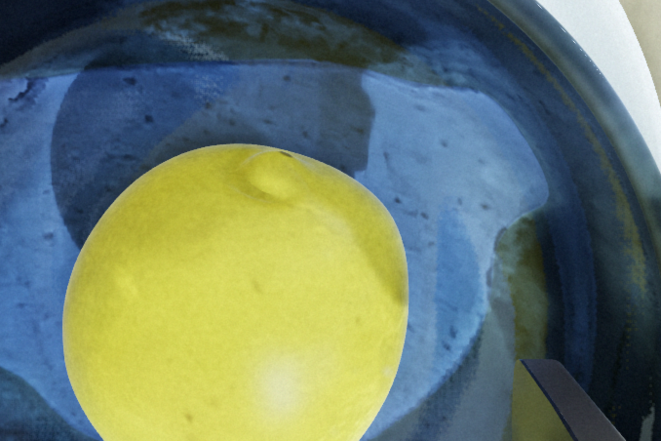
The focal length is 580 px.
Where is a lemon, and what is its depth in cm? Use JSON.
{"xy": [184, 296], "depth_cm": 9.1}
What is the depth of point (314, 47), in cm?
13.7
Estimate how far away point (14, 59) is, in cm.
13.1
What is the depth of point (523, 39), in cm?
9.9
